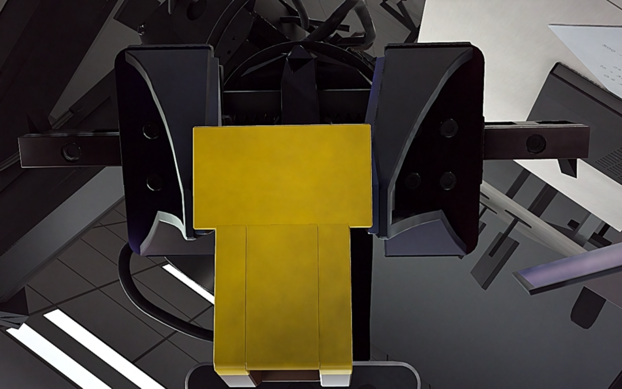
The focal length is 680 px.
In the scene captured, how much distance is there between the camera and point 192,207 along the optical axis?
125 millimetres

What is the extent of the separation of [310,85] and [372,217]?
83 millimetres

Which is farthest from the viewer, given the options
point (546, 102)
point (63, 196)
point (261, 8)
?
point (546, 102)

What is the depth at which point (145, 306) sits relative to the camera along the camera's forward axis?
0.209 m

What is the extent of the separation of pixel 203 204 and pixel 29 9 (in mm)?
354

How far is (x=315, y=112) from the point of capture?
195 mm

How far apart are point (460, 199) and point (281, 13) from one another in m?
0.172

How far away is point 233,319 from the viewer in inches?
4.63

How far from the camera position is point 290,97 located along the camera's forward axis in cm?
19.9

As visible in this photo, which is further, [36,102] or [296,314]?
[36,102]

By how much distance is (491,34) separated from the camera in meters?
0.768

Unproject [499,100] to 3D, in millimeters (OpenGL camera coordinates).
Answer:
(304, 152, -1089)

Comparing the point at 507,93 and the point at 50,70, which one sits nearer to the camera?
the point at 50,70

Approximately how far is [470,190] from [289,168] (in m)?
0.087

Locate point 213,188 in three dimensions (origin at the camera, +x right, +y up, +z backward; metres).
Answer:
(-0.017, 0.001, -0.121)

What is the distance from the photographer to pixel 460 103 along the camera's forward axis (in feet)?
0.615

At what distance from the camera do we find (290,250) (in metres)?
0.119
